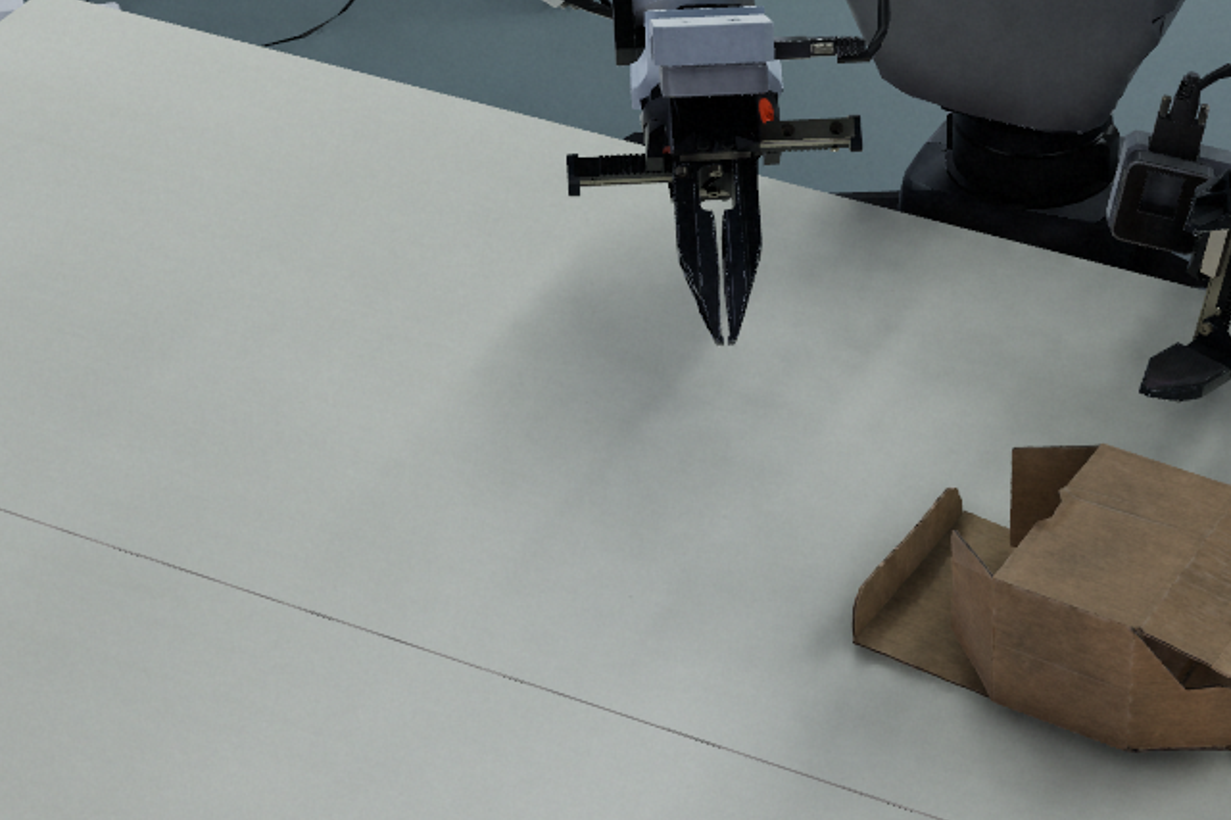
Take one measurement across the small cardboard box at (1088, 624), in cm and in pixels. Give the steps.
Physical span ≈ 12.0 cm
Edges: (1052, 723), (1151, 459)
Span in pixels = √((1151 − 1052)² + (723 − 459)²) = 282 px
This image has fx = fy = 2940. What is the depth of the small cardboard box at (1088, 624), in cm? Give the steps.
Depth = focal length × physical span / span in pixels = 2940 × 12.0 / 282 = 125.1 cm
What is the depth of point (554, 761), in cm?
118.0
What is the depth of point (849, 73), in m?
3.131
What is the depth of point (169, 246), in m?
1.471
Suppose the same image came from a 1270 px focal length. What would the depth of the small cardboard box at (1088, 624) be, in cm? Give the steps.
Depth = focal length × physical span / span in pixels = 1270 × 12.0 / 282 = 54.0 cm
